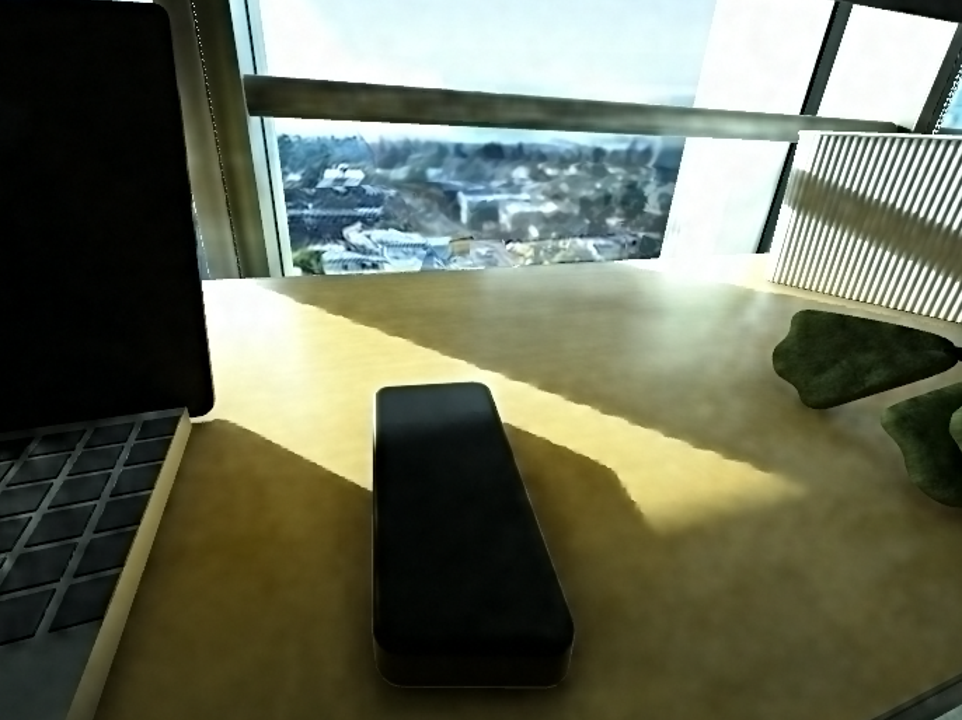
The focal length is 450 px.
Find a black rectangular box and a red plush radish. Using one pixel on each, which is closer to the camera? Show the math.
Black rectangular box: at (439, 482), depth ≈ 17.7 cm
Red plush radish: at (961, 461), depth ≈ 20.4 cm
Depths: 17.7 < 20.4
Closer: black rectangular box
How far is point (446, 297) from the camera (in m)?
0.429
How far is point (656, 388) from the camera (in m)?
0.291
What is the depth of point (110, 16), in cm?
23.4
